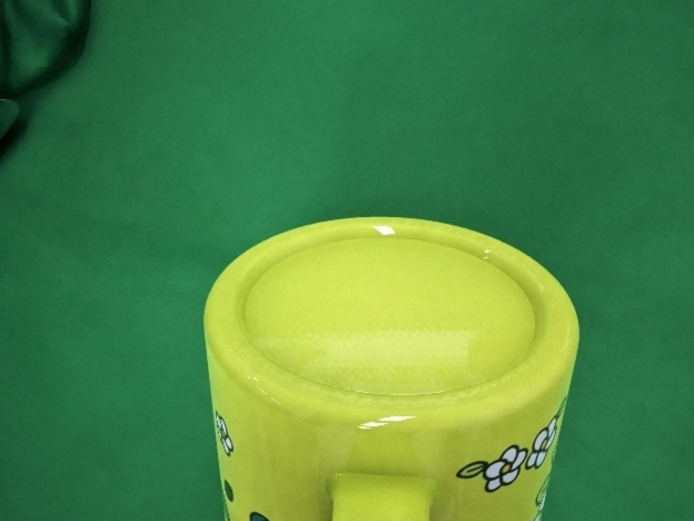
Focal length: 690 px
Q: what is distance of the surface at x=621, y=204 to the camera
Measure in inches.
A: It's about 10.2 inches away.
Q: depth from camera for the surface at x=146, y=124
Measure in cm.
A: Approximately 27.6 centimeters.
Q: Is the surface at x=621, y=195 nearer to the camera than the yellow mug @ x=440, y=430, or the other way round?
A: The yellow mug @ x=440, y=430 is nearer.
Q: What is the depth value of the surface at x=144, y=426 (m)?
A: It's about 0.251 meters away.
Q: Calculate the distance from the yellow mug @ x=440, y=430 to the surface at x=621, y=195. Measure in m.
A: Best guess: 0.170 meters.
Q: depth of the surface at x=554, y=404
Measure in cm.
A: Roughly 13.7 centimeters from the viewpoint.
